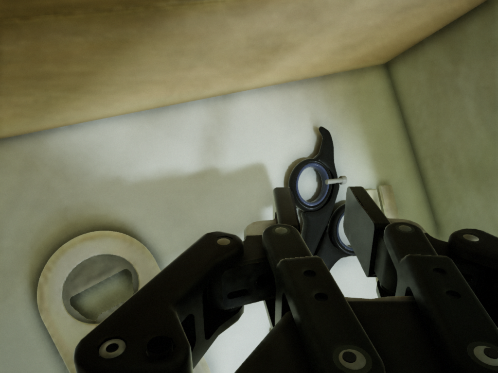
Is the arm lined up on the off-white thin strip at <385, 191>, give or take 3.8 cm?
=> No.
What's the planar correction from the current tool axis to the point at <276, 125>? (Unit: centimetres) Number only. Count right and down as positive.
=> -1.2, -2.2
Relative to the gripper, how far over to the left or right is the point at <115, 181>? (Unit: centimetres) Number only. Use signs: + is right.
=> -9.1
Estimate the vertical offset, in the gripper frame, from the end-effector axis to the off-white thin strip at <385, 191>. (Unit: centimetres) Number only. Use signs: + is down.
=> 1.8
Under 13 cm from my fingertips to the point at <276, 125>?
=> Yes.
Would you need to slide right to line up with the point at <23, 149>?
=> No.
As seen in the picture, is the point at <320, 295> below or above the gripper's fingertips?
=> Below.
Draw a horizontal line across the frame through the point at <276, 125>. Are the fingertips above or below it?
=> Below.
